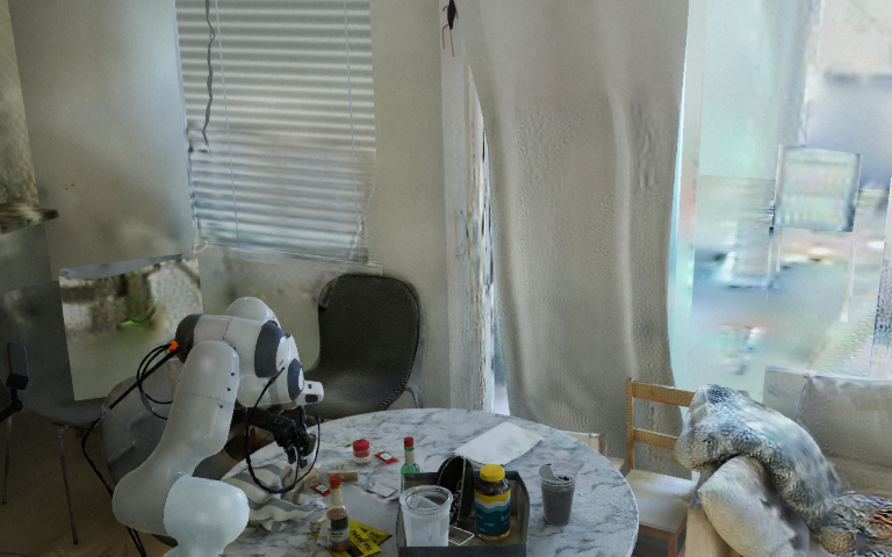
To fit around the yellow lidded jar located at (490, 497), the fingers should spread 0.08 metres.
In the real scene, the yellow lidded jar located at (490, 497) and the white paper located at (509, 436) are separated by 0.51 metres, point to point.
By my estimate, the tub located at (430, 532) is 2.29 metres from the camera.
Measured from the camera, the closer of the cup located at (561, 490) and the white paper located at (509, 436) is the cup.
